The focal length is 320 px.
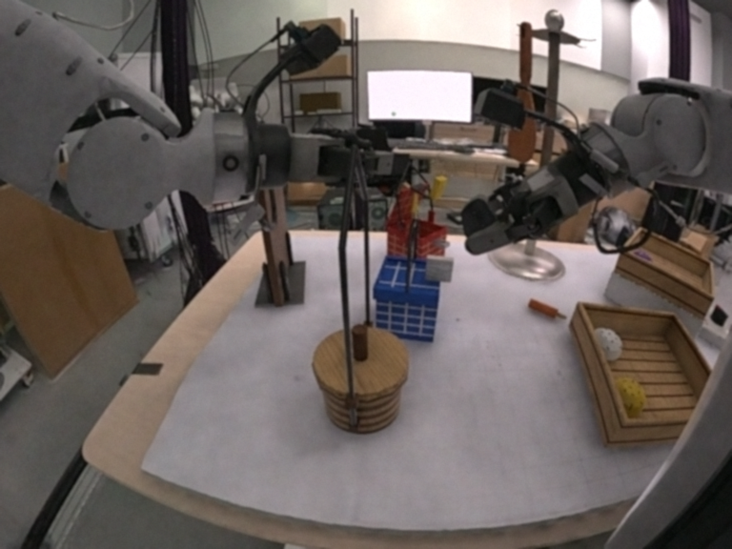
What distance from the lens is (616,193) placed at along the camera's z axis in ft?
0.782

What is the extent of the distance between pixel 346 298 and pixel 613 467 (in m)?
0.286

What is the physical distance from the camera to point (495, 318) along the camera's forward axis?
0.398 metres

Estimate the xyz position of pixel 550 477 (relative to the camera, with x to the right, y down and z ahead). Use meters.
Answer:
(0.155, 0.171, 0.204)

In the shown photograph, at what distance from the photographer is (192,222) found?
4.205 ft

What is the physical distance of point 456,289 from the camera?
18.15 inches

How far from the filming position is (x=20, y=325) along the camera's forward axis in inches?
31.94

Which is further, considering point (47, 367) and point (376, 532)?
point (47, 367)

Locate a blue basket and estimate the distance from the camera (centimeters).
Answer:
[396, 302], 34.7 centimeters

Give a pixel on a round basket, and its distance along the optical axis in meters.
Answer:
(366, 393), 0.226 meters

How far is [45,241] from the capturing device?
3.125ft

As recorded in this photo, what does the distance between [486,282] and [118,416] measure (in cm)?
53.3

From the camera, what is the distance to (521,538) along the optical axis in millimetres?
175

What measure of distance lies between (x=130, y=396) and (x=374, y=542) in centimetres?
31.3

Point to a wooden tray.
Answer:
[673,260]

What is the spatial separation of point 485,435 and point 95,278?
179.6 centimetres

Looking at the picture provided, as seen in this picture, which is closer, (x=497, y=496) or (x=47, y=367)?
(x=497, y=496)

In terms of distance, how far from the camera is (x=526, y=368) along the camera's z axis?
31.8cm

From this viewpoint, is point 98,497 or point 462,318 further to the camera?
point 98,497

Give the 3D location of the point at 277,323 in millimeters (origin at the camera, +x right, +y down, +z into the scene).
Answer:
(-112, 62, 398)
